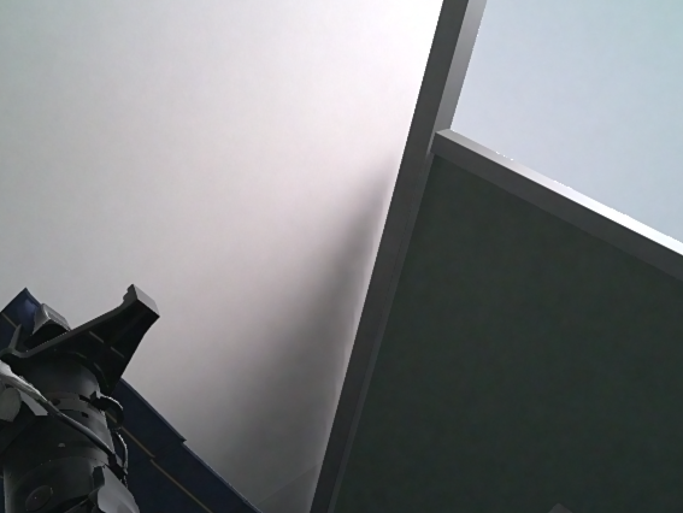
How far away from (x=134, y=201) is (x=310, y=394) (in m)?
0.788

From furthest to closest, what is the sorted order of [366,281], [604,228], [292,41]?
[366,281] → [604,228] → [292,41]

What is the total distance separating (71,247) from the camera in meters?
1.036

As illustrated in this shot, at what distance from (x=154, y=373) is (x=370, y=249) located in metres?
0.533

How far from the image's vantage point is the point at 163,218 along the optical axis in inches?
44.78

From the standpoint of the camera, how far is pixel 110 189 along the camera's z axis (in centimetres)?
103.8

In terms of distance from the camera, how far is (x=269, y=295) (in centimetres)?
143.6

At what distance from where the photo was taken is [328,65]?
4.102 ft

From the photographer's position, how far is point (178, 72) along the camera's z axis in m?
1.031

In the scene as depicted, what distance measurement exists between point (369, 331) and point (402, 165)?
38.8 cm

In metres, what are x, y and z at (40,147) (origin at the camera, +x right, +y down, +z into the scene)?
(-0.346, -0.125, 0.928)

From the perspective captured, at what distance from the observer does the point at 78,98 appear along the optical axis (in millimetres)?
936

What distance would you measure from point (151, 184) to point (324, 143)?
353 millimetres

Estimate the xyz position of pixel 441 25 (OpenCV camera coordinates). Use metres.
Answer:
(0.174, -0.402, 1.413)

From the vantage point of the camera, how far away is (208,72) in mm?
1070

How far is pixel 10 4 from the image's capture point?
2.689ft

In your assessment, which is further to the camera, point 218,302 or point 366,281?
point 366,281

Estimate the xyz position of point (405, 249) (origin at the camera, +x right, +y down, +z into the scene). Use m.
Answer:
(0.129, -0.013, 1.637)

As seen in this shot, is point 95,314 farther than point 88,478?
Yes

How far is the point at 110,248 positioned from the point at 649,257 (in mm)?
828

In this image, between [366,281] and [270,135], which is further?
[366,281]

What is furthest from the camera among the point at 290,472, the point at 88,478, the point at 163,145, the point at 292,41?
the point at 290,472

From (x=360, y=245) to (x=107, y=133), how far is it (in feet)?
2.288
